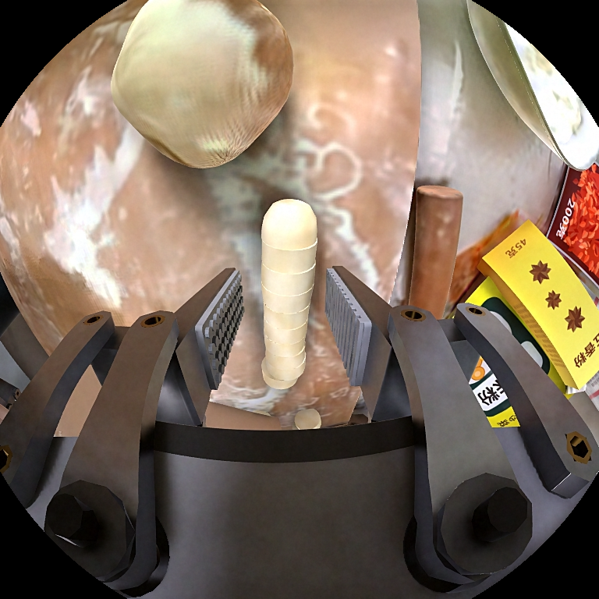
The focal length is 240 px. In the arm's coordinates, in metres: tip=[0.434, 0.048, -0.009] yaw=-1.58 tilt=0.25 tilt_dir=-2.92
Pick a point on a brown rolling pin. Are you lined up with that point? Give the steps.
Brown rolling pin: pixel (430, 267)
Where the gripper would land: (282, 270)
Error right in the image ≈ 0.090 m
Error up in the image ≈ 0.002 m
Image right, in the arm's axes = (cos(yaw), sin(yaw)) = (cos(-1.58), sin(-1.58)) = (-0.009, -1.000)
Image up, in the arm's axes = (-sin(yaw), cos(yaw)) = (1.000, -0.009)
Move = error right · image right + error up · image up = 0.090 · (-0.009, -1.000) + 0.002 · (1.000, -0.009) = (0.001, -0.090) m
New position = tip + move = (0.434, 0.048) + (0.001, -0.090) = (0.435, -0.042) m
Length of the move = √(0.001² + (-0.090)²) = 0.090 m
Lined up (within 0.02 m)? 0.090 ≥ 0.02, so no
